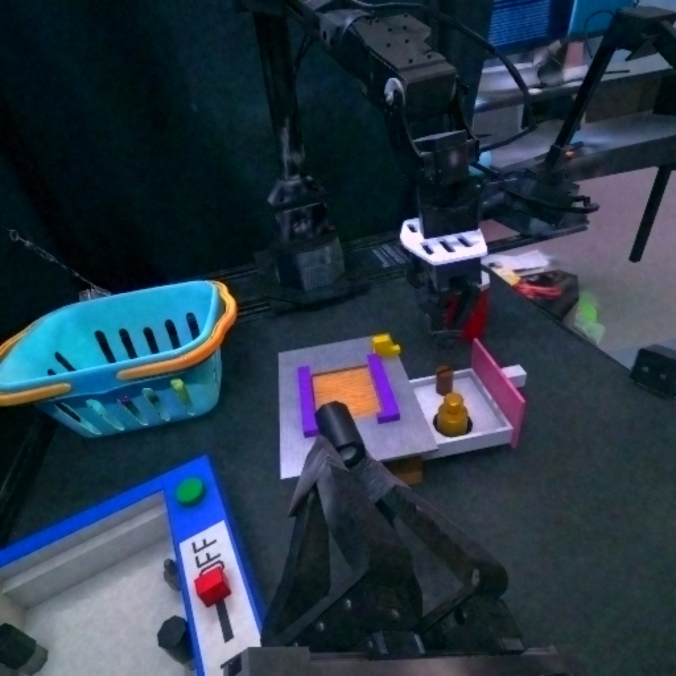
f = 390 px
* **nearest pick (the teal basket at (29, 358), point (268, 523)):** Point (268, 523).
* **the brown slotted cylinder at (442, 384) observed depth:** 439 mm.
* **the weight at (450, 425) camera depth:** 398 mm.
* **the dark grey hollow cylinder at (347, 439) camera distance:** 185 mm.
* **the weight at (450, 425) ↔ the teal basket at (29, 358) distance:** 504 mm.
* **greater camera distance (point (185, 292), point (465, 448)):** Point (185, 292).
* **3D distance between the dark grey hollow cylinder at (347, 439) and point (465, 448):** 251 mm.
* **point (11, 185) camera distance:** 643 mm.
